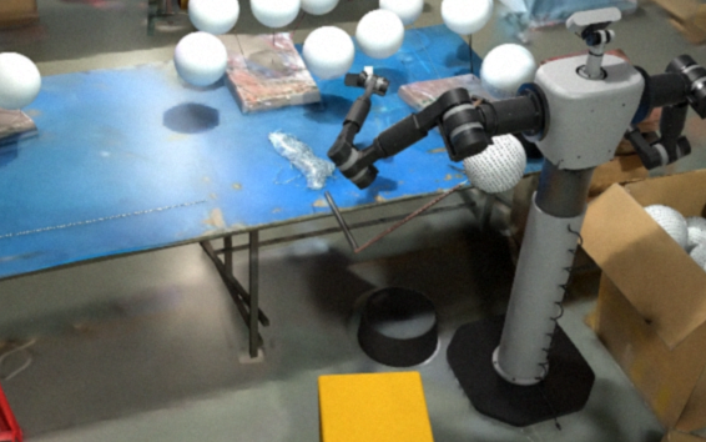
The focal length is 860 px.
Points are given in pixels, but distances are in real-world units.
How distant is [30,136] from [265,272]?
1.114 meters

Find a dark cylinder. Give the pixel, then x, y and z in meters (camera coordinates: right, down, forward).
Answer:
[408, 311], at (0.218, 0.355, 3.389)

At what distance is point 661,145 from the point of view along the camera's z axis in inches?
119.26

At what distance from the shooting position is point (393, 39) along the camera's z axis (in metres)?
3.407

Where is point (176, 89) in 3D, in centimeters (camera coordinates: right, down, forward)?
(-73.0, -54.4, 354.5)

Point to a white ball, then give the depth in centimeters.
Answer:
(327,58), 319.4 centimeters

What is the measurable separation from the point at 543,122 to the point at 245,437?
152.5 centimetres

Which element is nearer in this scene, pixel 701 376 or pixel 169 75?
pixel 701 376

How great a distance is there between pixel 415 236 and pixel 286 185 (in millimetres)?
1049

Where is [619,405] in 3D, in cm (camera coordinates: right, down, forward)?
(100.3, 69.3, 325.9)

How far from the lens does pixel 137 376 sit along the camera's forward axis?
3.258 meters

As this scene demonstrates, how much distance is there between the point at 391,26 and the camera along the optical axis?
339.4cm

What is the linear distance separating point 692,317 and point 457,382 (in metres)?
0.931

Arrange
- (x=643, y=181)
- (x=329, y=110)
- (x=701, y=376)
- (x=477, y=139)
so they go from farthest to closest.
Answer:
1. (x=329, y=110)
2. (x=643, y=181)
3. (x=701, y=376)
4. (x=477, y=139)

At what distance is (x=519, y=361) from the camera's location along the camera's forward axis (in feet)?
10.498

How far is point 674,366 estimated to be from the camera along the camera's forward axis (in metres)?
3.055

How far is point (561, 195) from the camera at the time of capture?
2713 millimetres

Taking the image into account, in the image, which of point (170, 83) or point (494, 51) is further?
point (170, 83)

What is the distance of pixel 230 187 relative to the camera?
9.990 feet
